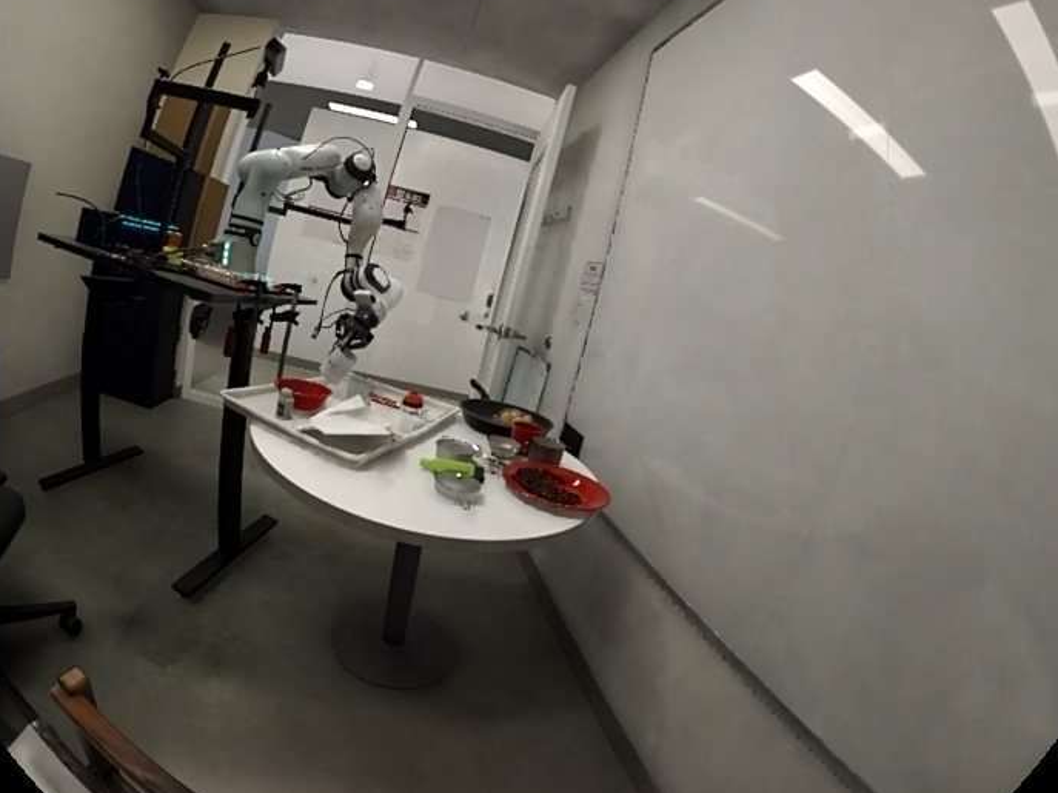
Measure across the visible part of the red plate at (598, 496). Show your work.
True size ≈ 25.8 cm
Edges: (502, 472), (611, 500)
Size in pixels = √((611 − 502)² + (500 − 472)²) = 113 px
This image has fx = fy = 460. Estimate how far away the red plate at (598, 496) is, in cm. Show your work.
Depth = focal length × true size / size in pixels = 460 × 25.8 / 113 = 105.0 cm
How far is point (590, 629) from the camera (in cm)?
123.7
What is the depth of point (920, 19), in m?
0.490
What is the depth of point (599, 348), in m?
1.659
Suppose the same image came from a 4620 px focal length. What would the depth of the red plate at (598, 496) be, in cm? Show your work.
Depth = focal length × true size / size in pixels = 4620 × 25.8 / 113 = 1054.8 cm
